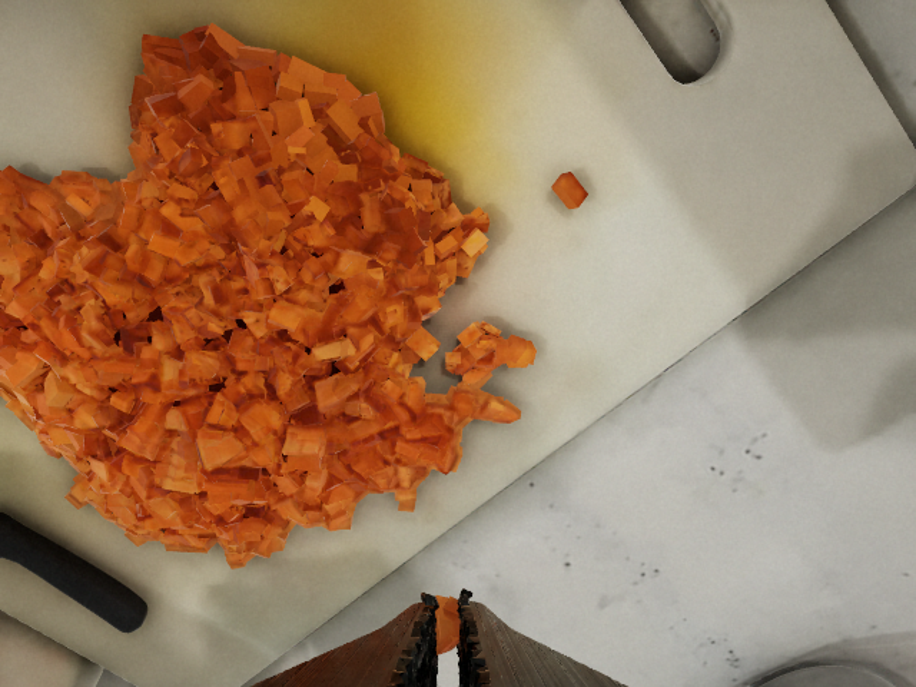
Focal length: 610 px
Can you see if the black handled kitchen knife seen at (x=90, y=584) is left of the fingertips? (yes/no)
yes
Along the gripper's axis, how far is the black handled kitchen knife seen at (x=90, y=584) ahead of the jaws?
5.6 inches
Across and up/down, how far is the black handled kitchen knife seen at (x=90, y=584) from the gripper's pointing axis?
6.9 inches to the left; 2.7 inches down
